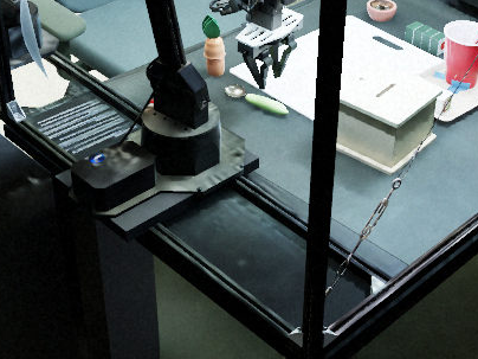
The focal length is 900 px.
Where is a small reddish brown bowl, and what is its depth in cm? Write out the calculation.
Pixel: (380, 10)
Edges: (367, 9), (396, 9)
Size in pixels = 396 - 367 = 29 px
True size ~ 6.5 cm
Distance from the camera = focal length * true size / size in pixels = 900 * 6.5 / 29 = 201.7 cm
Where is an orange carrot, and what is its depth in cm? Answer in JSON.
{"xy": [212, 42], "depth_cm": 173.5}
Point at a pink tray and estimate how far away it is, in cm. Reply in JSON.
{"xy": [459, 106], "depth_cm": 174.2}
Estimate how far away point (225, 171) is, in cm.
145.9
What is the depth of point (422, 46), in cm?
192.1
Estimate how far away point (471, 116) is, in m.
1.720
